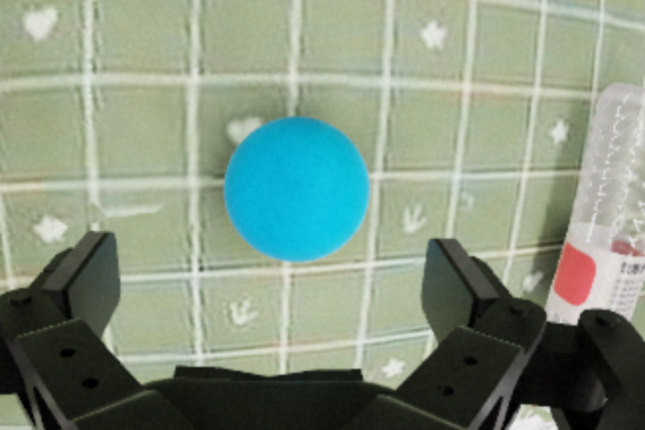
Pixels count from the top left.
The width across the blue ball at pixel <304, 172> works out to 6cm.
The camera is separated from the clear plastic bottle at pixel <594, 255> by 28cm.
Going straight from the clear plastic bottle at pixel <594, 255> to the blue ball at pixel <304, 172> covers 19cm.
